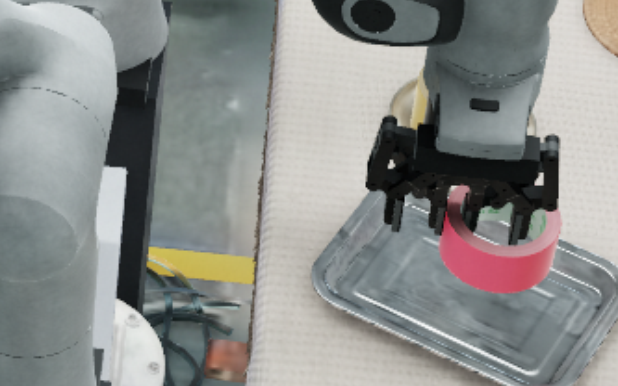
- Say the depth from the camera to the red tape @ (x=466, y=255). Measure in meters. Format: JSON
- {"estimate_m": 2.68}
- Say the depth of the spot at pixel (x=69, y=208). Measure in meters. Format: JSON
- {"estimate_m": 2.31}
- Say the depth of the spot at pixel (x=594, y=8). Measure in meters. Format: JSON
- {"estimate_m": 3.10}
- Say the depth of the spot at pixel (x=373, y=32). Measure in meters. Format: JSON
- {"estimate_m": 2.22}
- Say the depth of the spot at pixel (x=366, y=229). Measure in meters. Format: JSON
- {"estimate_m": 2.84}
